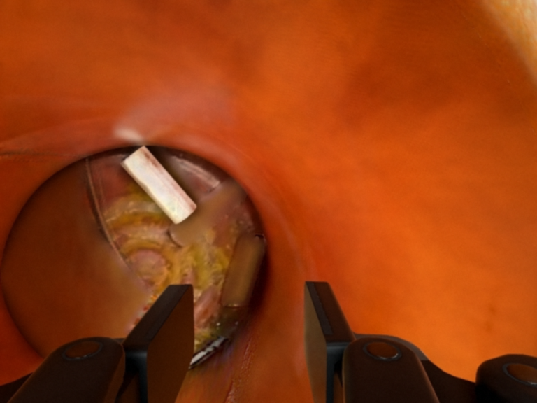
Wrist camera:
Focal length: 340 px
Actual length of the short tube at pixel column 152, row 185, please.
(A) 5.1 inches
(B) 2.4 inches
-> (B)
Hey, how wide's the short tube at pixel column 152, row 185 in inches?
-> 0.9 inches
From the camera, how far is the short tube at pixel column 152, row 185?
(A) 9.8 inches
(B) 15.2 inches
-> (A)
